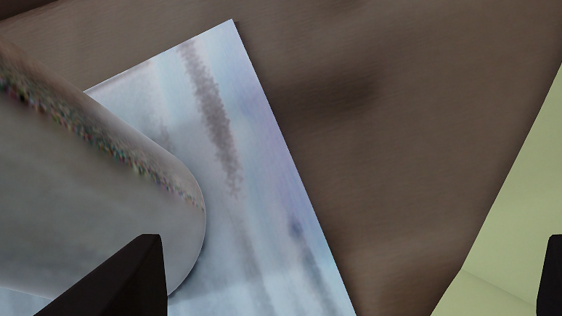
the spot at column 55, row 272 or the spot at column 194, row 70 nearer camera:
The spot at column 55, row 272.
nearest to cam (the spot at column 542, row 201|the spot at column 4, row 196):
The spot at column 4, row 196.
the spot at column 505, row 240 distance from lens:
267 mm.
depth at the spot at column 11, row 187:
198 mm.
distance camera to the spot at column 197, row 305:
297 mm.
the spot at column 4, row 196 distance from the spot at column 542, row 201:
168 mm.
